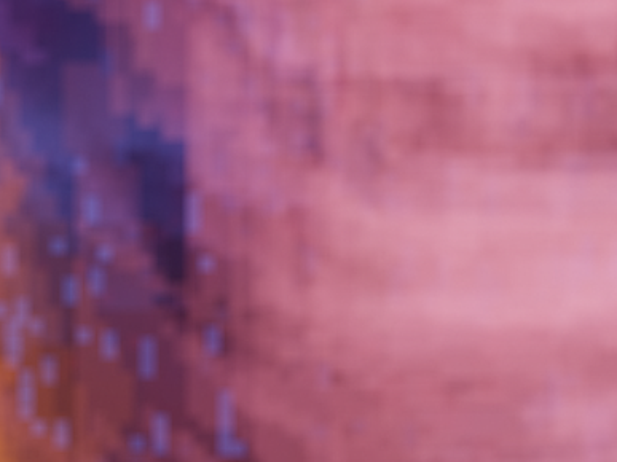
What's the depth to the spot at pixel [292, 321]? Roughly is fine.
Answer: 0.03 meters.
Say the depth of the spot at pixel [346, 255]. Roughly is fine.
Answer: 0.03 meters.
the camera and the spot at pixel [246, 389] less than 0.05 meters apart? Reply YES or NO.
Answer: YES.
how far away is the spot at pixel [110, 273] from the camera in this shot
Roughly is fine.
Answer: 0.03 meters.
What is the distance between the camera and the spot at pixel [378, 422]? Roughly is fine.
Answer: 0.03 meters.
What's the depth of the spot at pixel [327, 252] in this frame? Roughly is fine.
Answer: 0.03 meters.
